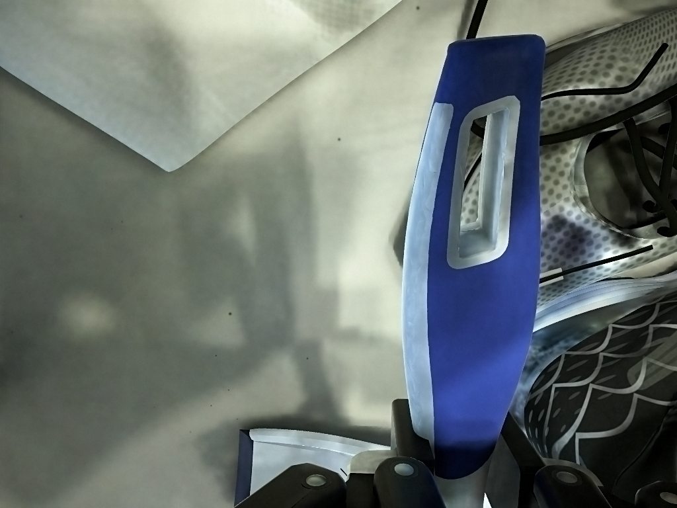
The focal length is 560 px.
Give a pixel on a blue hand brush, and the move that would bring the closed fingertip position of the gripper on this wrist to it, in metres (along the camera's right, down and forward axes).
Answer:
(452, 301), offset (-0.007, -0.042, -0.046)

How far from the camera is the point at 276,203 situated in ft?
0.92

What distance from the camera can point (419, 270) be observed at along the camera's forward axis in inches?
4.61

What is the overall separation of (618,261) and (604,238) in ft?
0.05

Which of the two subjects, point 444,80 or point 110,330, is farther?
point 110,330

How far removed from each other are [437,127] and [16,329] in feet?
0.82

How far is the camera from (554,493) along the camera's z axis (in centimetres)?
11.0

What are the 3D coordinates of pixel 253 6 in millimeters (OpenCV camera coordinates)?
(-35, -102, 232)

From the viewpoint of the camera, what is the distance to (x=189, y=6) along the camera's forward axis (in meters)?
0.22

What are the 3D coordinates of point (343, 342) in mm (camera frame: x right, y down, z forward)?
(3, 47, 299)

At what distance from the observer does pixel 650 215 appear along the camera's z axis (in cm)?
24.0

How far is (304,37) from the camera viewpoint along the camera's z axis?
23.9 cm

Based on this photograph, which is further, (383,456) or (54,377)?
(54,377)

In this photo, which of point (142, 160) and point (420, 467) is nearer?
point (420, 467)

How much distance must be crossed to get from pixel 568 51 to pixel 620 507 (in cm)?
21.4

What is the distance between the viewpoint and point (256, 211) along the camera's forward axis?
0.915 ft

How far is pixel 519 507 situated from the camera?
125 mm

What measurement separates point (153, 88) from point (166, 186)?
0.06 meters
